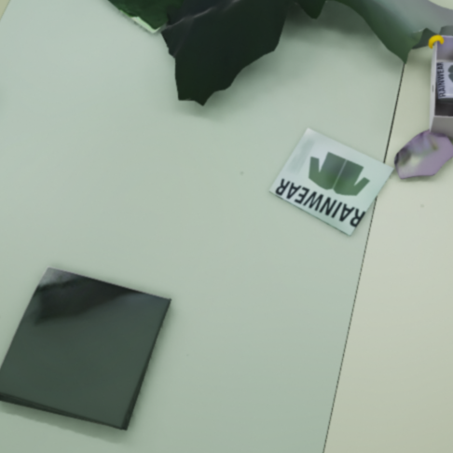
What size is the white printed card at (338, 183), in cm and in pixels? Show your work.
Real size ~ 25.7 cm
Endpoints: (290, 157), (372, 202)
Size in the image = sqrt((372 - 290)**2 + (202 - 157)**2) = 94 px
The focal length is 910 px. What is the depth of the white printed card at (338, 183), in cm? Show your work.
Distance from the camera = focal length * real size / size in the image = 910 * 25.7 / 94 = 248.8 cm
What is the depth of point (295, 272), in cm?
231.0
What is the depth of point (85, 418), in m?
2.09
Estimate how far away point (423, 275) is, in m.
2.30
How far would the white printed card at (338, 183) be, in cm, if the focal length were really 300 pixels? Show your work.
Distance from the camera = focal length * real size / size in the image = 300 * 25.7 / 94 = 82.0 cm
